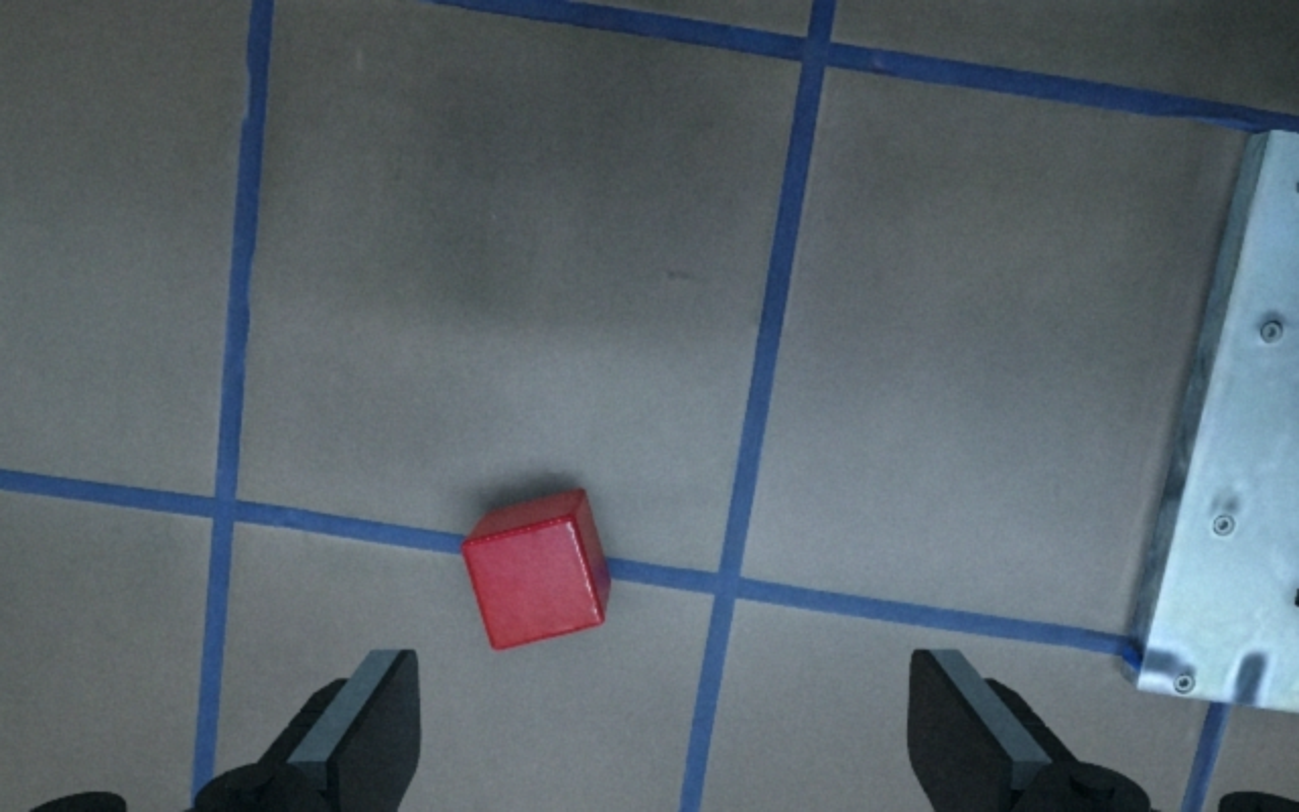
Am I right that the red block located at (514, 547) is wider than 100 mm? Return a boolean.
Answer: False
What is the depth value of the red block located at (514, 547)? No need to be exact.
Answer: The estimated depth of the red block located at (514, 547) from the camera is 34 cm.
